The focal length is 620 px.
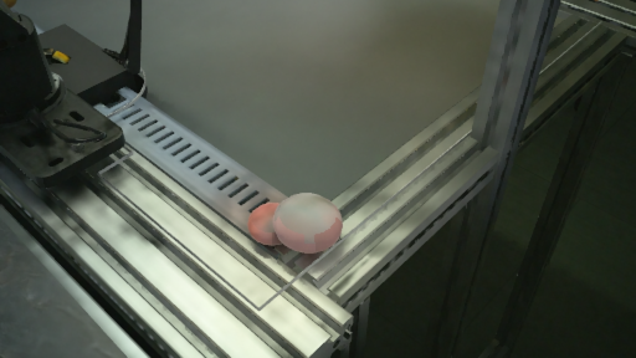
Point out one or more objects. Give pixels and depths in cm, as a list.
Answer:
- pink rounded toy (306, 230): 37.9 cm

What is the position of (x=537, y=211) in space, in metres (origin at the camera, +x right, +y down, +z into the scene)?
(0.527, 0.079, 1.480)

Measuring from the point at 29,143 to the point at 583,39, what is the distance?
19.64 inches

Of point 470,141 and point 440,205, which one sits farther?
point 470,141

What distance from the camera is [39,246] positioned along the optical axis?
0.42 metres

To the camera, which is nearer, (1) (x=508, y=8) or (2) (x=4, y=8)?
(1) (x=508, y=8)

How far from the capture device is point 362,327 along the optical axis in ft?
1.42

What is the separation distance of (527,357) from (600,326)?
181 mm

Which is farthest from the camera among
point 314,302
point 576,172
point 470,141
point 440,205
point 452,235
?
point 576,172

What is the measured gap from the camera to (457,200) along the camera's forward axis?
467 mm

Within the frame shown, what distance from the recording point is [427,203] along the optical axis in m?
0.43

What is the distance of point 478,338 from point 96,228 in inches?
38.41

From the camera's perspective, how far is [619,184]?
1.55 metres

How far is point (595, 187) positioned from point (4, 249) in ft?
4.76

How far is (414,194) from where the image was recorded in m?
0.44

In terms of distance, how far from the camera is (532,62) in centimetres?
42.3

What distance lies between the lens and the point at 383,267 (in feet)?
1.38

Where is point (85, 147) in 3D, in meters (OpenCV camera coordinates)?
(-0.166, -0.023, 0.440)
